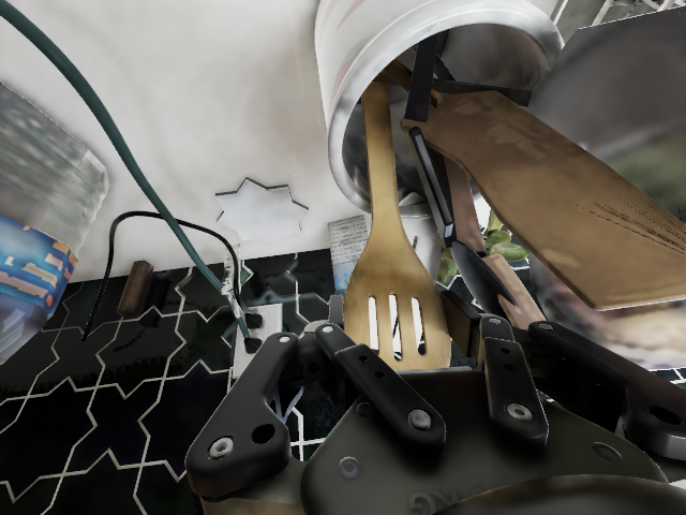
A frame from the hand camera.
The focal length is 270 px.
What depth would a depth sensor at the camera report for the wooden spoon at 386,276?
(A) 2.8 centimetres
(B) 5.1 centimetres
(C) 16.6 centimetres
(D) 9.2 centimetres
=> C
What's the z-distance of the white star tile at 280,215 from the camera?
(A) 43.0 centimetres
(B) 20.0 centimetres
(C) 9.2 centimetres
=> A
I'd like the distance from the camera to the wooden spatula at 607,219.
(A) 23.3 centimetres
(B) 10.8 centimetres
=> B
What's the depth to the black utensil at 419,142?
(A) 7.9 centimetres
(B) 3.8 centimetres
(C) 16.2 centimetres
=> C
